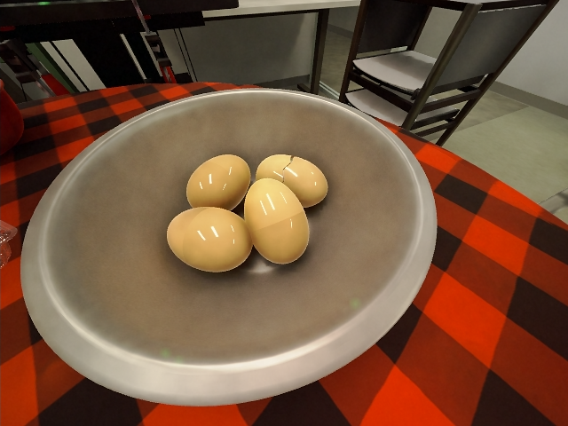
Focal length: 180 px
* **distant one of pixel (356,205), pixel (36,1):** Pixel (36,1).
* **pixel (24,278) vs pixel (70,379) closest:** Pixel (24,278).
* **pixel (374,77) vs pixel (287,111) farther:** Pixel (374,77).
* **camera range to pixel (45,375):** 0.105 meters.
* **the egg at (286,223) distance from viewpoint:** 0.113 meters.
